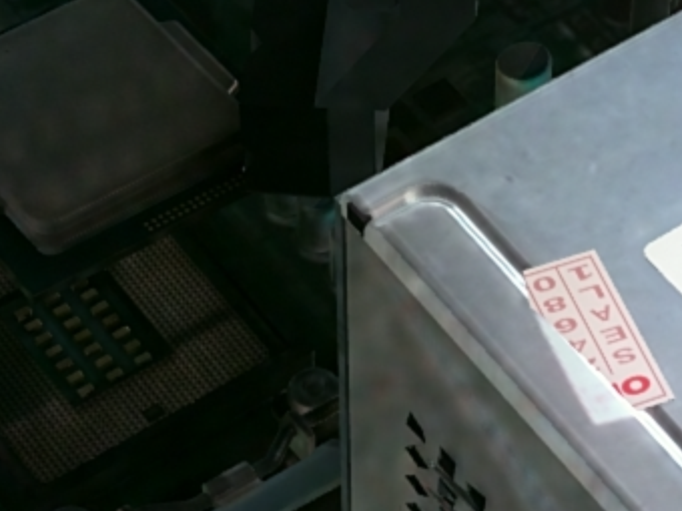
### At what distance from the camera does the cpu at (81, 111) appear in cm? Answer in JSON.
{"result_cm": 40.3}

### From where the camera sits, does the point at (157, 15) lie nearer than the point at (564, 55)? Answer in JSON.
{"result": true}

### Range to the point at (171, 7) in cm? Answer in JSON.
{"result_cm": 41.9}

